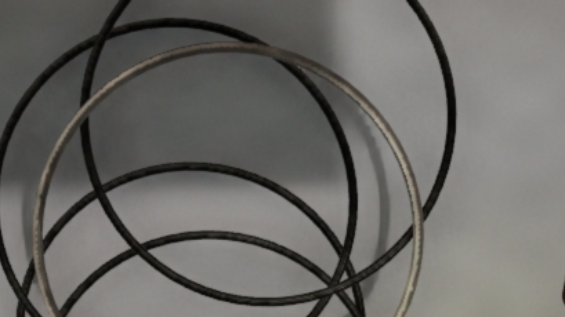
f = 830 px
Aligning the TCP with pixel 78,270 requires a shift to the left.
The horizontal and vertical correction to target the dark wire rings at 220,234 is two millimetres right and twenty-seven millimetres down.
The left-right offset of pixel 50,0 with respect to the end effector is twenty-five millimetres left.
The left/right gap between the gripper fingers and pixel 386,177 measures thirty millimetres right.
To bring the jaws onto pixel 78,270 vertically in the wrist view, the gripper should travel thirty-five millimetres down.
